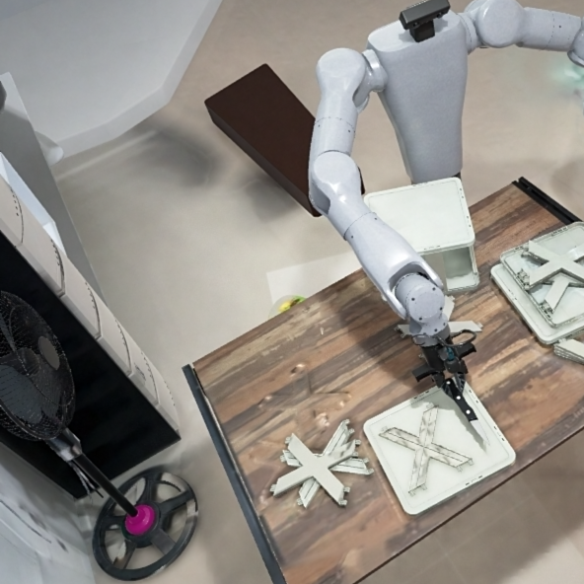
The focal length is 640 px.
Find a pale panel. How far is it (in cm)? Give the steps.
Position in the image: (460, 439)
Edge pixels: (385, 472), (489, 416)
Size in pixels = sqrt((489 - 385)**2 + (472 - 416)**2) = 118 px
Real size ~ 25.4 cm
Depth = focal length * real size / size in pixels = 640 * 25.4 / 118 = 137.8 cm
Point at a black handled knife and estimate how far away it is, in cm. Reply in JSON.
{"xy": [474, 417], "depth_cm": 133.7}
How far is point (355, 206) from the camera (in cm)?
130.6
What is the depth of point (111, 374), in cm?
207.0
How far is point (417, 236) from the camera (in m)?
1.554
